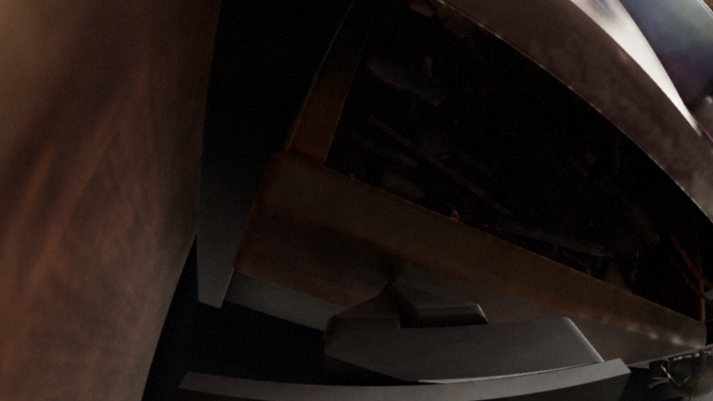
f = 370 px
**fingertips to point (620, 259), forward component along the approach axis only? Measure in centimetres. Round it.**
13 cm.

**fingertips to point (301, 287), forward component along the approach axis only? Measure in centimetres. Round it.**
3 cm.

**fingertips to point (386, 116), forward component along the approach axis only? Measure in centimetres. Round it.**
9 cm.

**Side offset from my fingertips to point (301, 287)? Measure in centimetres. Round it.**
Left 5 cm.

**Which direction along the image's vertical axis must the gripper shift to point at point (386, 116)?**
Up.

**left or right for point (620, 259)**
Right.

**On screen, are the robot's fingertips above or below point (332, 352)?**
Above.

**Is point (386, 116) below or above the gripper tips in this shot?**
Above.

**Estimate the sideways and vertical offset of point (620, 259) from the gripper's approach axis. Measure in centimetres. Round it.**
Right 24 cm, down 5 cm.

